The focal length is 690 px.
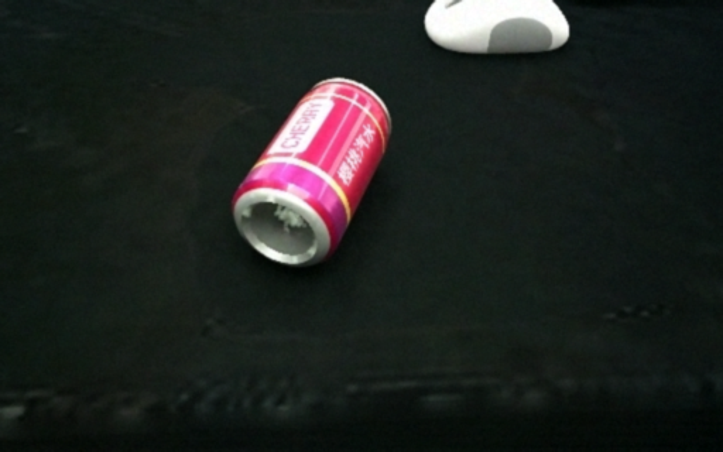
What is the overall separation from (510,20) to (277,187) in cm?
24.4

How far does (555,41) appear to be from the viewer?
18.55 inches

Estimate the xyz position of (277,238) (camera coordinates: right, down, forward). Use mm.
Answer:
(-38, 5, 314)

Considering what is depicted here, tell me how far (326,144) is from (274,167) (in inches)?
1.10

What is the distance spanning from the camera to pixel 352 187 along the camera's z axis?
31.3cm

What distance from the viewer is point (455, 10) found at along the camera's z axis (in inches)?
18.37

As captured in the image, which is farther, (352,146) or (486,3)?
(486,3)

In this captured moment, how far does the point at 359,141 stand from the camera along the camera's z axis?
32.5cm

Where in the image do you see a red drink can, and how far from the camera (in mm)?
(285, 191), 290 mm

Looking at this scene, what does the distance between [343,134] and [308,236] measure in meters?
0.051

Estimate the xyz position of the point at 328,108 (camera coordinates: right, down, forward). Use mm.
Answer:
(-16, -56, 329)

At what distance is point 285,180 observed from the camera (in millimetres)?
291

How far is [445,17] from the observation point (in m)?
0.468

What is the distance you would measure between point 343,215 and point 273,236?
0.114ft

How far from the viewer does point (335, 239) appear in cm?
30.2

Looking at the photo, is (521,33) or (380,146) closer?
(380,146)

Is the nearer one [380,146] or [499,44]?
[380,146]

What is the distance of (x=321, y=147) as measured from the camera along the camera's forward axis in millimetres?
309
